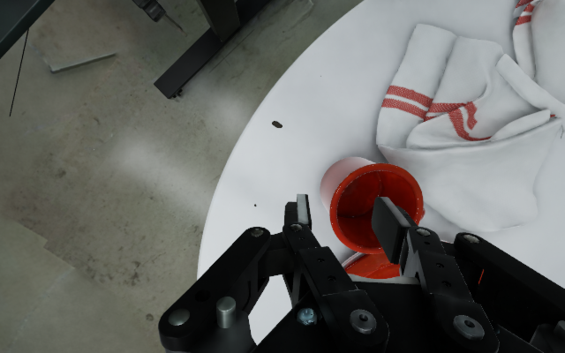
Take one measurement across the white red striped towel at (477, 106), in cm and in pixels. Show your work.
Physical size ~ 19.1 cm
Edge pixels: (440, 214), (499, 44)
Apparent size = sqrt((499 - 440)**2 + (214 - 44)**2) = 180 px
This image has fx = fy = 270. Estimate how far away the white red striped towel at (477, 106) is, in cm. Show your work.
Depth = focal length * physical size / apparent size = 270 * 19.1 / 180 = 28.6 cm
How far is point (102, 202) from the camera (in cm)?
105.6
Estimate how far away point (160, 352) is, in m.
1.233
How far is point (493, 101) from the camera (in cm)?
30.5
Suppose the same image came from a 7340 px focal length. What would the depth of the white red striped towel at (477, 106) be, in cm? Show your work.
Depth = focal length * physical size / apparent size = 7340 * 19.1 / 180 = 778.9 cm
